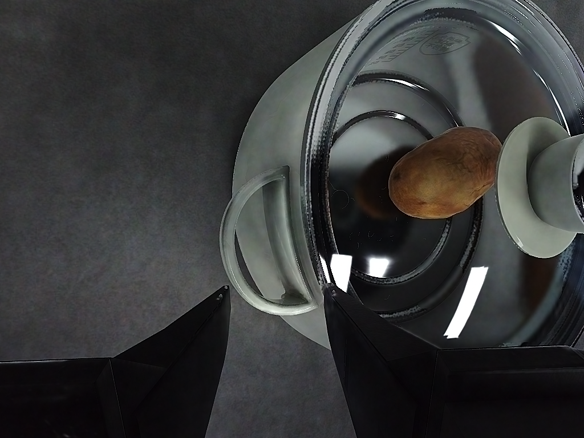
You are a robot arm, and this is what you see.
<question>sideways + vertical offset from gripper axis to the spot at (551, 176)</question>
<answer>Move the gripper 11.9 centimeters right and 3.7 centimeters up.</answer>
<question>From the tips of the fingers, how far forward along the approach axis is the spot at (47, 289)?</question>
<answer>About 9.7 centimeters.</answer>
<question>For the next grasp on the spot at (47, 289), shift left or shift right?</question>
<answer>Going by the photo, left.</answer>
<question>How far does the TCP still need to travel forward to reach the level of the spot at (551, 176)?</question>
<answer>Around 3.2 centimeters forward.</answer>
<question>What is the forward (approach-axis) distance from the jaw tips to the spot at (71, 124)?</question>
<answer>13.6 centimeters.</answer>
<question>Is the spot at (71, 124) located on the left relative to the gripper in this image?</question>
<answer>Yes.</answer>
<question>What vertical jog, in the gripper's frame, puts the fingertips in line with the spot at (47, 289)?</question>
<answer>The up/down move of the end effector in its own frame that lines it up with the spot at (47, 289) is 4.8 centimeters down.</answer>
